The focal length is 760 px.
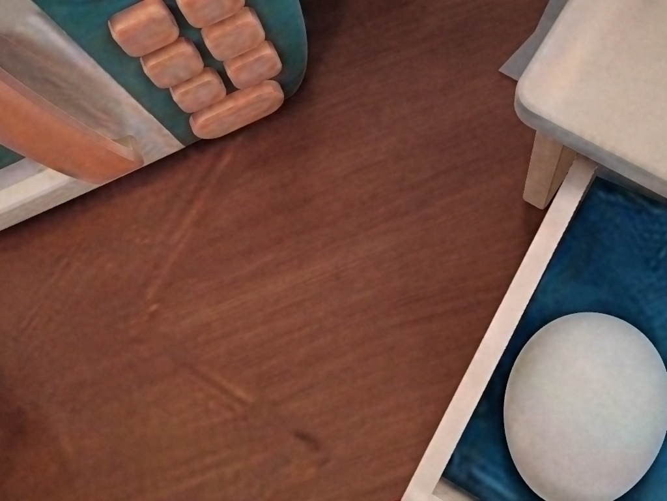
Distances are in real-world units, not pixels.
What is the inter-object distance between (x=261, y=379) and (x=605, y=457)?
0.434 ft

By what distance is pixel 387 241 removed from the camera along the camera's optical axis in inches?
11.20

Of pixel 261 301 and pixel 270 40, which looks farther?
pixel 261 301

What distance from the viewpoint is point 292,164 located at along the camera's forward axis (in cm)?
29.8

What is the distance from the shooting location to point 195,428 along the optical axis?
0.926 feet

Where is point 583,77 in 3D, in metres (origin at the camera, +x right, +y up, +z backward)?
(0.059, 0.041, -0.180)

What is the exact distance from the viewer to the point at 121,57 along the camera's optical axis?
9.05 inches

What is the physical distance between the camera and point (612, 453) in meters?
0.189

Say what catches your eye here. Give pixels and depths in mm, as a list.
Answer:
- white rounded toy (566, 383): 192 mm

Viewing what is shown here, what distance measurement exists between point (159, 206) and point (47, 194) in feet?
0.138

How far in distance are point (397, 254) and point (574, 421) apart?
10.8 cm

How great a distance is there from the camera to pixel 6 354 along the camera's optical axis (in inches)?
11.92

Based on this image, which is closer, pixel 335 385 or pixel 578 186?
pixel 578 186

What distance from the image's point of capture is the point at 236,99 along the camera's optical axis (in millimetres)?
273

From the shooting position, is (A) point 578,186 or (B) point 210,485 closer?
(A) point 578,186

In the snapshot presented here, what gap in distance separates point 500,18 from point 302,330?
5.61 inches

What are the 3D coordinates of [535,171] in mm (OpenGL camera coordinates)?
(63, 25, -238)

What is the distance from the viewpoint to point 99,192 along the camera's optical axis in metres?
0.311
